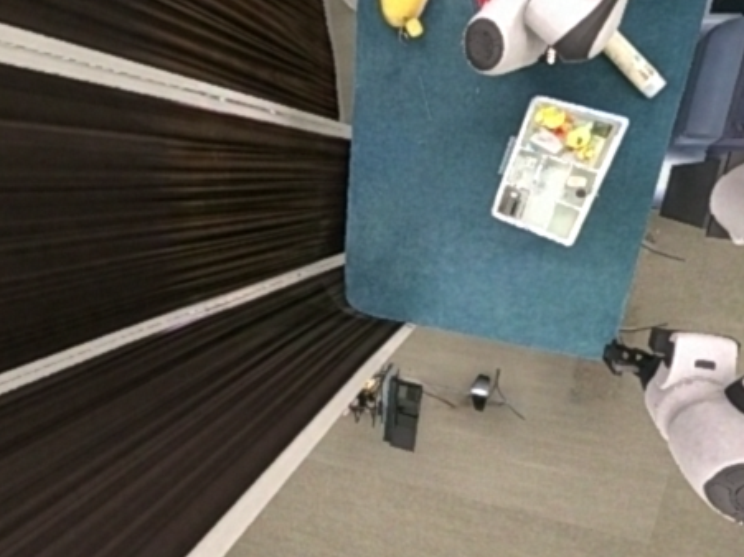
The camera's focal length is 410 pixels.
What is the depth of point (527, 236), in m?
0.97
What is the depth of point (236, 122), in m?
0.99
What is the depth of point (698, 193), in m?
0.92
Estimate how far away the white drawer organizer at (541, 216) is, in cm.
75.8
